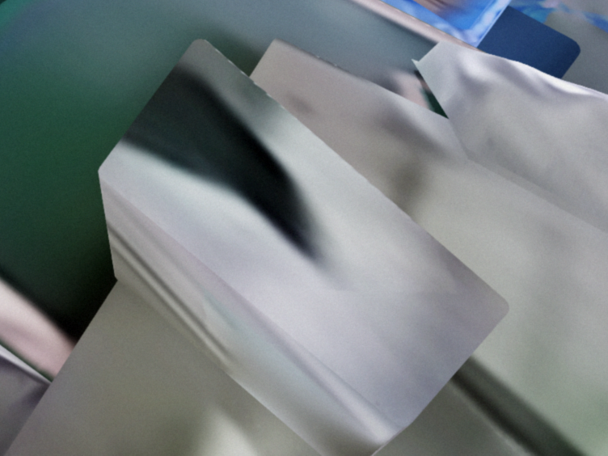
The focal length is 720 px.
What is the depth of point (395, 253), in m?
0.203
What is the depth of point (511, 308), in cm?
28.0
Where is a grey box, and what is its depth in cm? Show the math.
Pixel: (351, 283)
Edge pixels: (127, 130), (434, 396)
Span in pixels = sqrt((434 - 127)^2 + (396 - 130)^2) = 406 px
True span ≈ 11.2 cm
Distance from the camera = focal length * true span / span in pixels = 720 * 11.2 / 406 = 19.9 cm
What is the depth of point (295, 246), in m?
0.197
